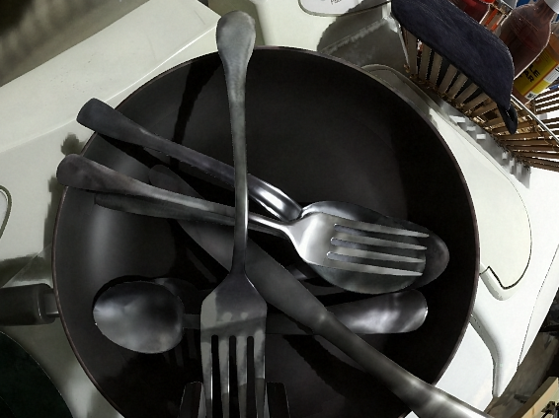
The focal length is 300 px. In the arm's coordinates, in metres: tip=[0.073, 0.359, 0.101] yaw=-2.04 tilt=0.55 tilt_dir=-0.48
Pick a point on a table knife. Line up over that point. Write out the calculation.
Table knife: at (288, 296)
Where the gripper would land: (236, 381)
Gap right in the image ≈ 0.022 m
Gap up in the image ≈ 0.045 m
Image right, in the arm's axes = (cos(yaw), sin(yaw)) = (cos(-2.04), sin(-2.04)) = (-0.452, -0.892)
Image up, in the arm's axes = (-sin(yaw), cos(yaw)) = (0.892, -0.452)
Move = gap right × image right + gap up × image up = 0.022 × (-0.452, -0.892) + 0.045 × (0.892, -0.452) = (0.030, -0.040) m
Goal = tip + move = (0.073, 0.359) + (0.030, -0.040) = (0.103, 0.319) m
Distance to move = √(0.030² + (-0.040)²) = 0.050 m
Already lined up (within 0.02 m)? 0.050 ≥ 0.02, so no
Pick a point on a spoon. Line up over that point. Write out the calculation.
Spoon: at (98, 122)
Where the gripper would land: (236, 381)
Gap right in the image ≈ -0.071 m
Gap up in the image ≈ 0.127 m
Image right, in the arm's axes = (cos(yaw), sin(yaw)) = (cos(-2.04), sin(-2.04)) = (-0.452, -0.892)
Image up, in the arm's axes = (-sin(yaw), cos(yaw)) = (0.892, -0.452)
Move = gap right × image right + gap up × image up = -0.071 × (-0.452, -0.892) + 0.127 × (0.892, -0.452) = (0.145, 0.006) m
Goal = tip + move = (0.073, 0.359) + (0.145, 0.006) = (0.218, 0.365) m
Distance to move = √(0.145² + 0.006²) = 0.145 m
Already lined up (within 0.02 m)? 0.145 ≥ 0.02, so no
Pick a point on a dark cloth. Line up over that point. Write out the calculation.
Dark cloth: at (436, 15)
Where the gripper would land: (236, 381)
Gap right in the image ≈ 0.204 m
Gap up in the image ≈ 0.294 m
Image right, in the arm's axes = (cos(yaw), sin(yaw)) = (cos(-2.04), sin(-2.04)) = (-0.452, -0.892)
Image up, in the arm's axes = (-sin(yaw), cos(yaw)) = (0.892, -0.452)
Move = gap right × image right + gap up × image up = 0.204 × (-0.452, -0.892) + 0.294 × (0.892, -0.452) = (0.170, -0.315) m
Goal = tip + move = (0.073, 0.359) + (0.170, -0.315) = (0.243, 0.044) m
Distance to move = √(0.170² + (-0.315)²) = 0.358 m
Already lined up (within 0.02 m)? 0.358 ≥ 0.02, so no
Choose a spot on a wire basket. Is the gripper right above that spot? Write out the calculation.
Wire basket: at (508, 140)
Where the gripper would land: (236, 381)
Gap right in the image ≈ 0.345 m
Gap up in the image ≈ 0.198 m
Image right, in the arm's axes = (cos(yaw), sin(yaw)) = (cos(-2.04), sin(-2.04)) = (-0.452, -0.892)
Image up, in the arm's axes = (-sin(yaw), cos(yaw)) = (0.892, -0.452)
Move = gap right × image right + gap up × image up = 0.345 × (-0.452, -0.892) + 0.198 × (0.892, -0.452) = (0.021, -0.397) m
Goal = tip + move = (0.073, 0.359) + (0.021, -0.397) = (0.094, -0.038) m
Distance to move = √(0.021² + (-0.397)²) = 0.398 m
Lined up (within 0.02 m)? 0.398 ≥ 0.02, so no
